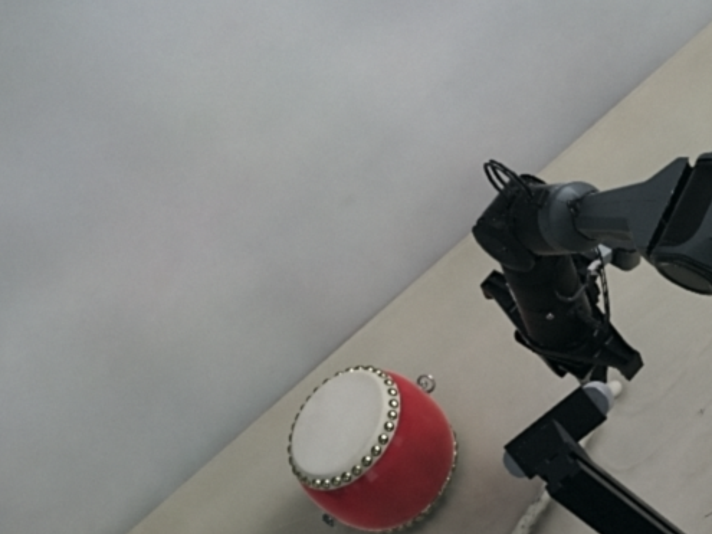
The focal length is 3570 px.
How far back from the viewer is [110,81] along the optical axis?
3.147 meters

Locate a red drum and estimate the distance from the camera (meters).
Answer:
(370, 448), 3.150 meters

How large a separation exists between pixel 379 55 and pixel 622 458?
1.416 ft

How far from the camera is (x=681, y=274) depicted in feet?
8.798

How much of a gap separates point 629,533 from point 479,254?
2.938 ft

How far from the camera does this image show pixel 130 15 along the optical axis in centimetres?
311.1

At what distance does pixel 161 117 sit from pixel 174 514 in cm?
44.9

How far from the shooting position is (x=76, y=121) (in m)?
3.162

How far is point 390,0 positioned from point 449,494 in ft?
1.462

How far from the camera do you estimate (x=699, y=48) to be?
330.1cm

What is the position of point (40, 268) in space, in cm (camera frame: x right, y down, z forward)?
(-28.7, 0.1, 324.7)

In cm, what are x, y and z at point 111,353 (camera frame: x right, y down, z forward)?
(-22.8, 8.1, 333.1)

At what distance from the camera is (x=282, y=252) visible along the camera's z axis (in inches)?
130.75

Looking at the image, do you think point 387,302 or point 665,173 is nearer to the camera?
point 665,173

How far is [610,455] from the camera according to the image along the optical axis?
10.192 ft

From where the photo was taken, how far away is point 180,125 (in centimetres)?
319.9

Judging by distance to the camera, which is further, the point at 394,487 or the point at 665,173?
the point at 394,487

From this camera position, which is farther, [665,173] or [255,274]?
[255,274]
